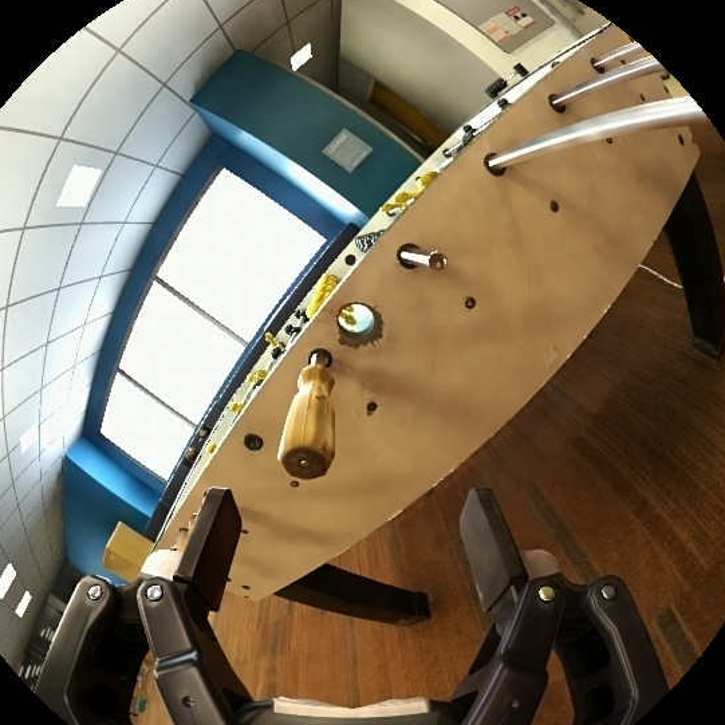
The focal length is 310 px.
When you look at this picture and think about how far things are from the camera, which would you say is nearer, the spot at column 394, row 438 or the foosball rod near column 307, row 426? -> The foosball rod near column 307, row 426
Give me the range from the camera to the spot at column 308, row 381. -> Approx. 26.3 centimeters
camera to the spot at column 275, row 572 longer than camera to the spot at column 499, row 263? Return a boolean. -> True
From the camera, how far is the spot at column 643, row 420? -> Approx. 60.9 centimeters
How far off is the spot at column 595, row 409 from whoever took this picture? -> Approx. 78.3 centimeters
I want to know how far the foosball rod near column 307, row 426 is from the spot at column 548, row 521. -> Approx. 87.5 centimeters
depth from camera for the spot at column 548, row 521 -> Approx. 69.2 centimeters
